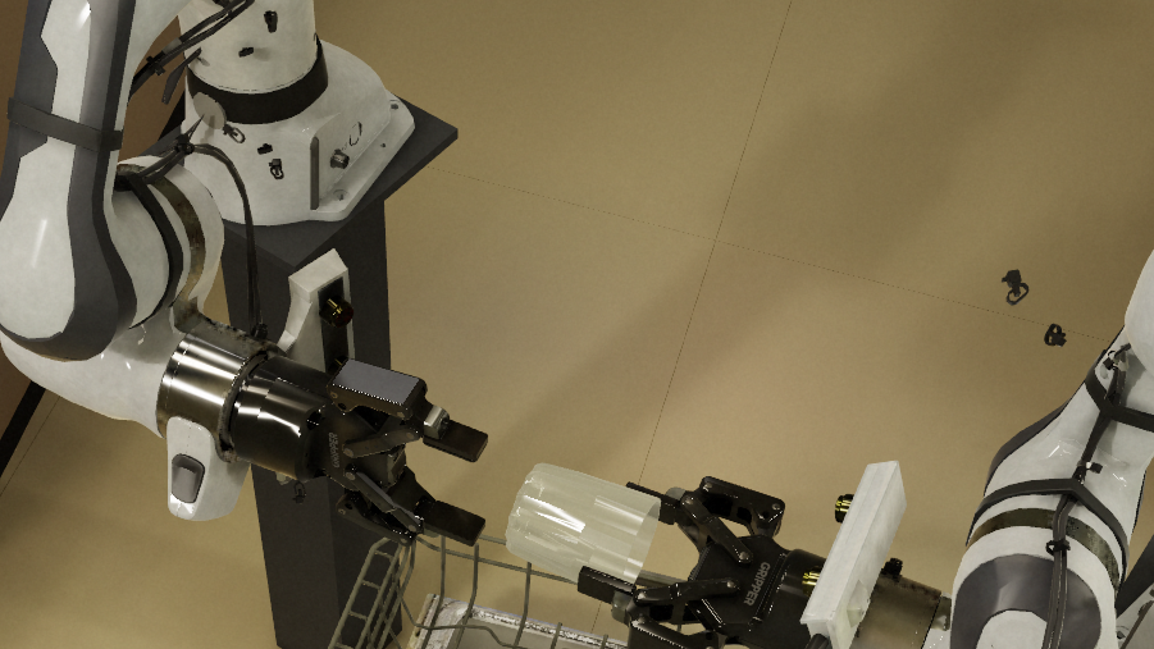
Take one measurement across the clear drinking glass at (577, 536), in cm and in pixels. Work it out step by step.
Real size: about 6.8 cm
Endpoints: (564, 577), (597, 477)
Size in pixels = sqrt((597 - 564)^2 + (577 - 477)^2) = 105 px
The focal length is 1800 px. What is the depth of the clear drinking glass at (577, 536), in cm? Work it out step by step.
Distance = focal length * real size / size in pixels = 1800 * 6.8 / 105 = 116.6 cm
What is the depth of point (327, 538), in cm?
203.6
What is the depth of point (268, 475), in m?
2.013
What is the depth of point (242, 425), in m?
1.178
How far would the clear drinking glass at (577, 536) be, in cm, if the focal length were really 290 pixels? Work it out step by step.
Distance = focal length * real size / size in pixels = 290 * 6.8 / 105 = 18.8 cm
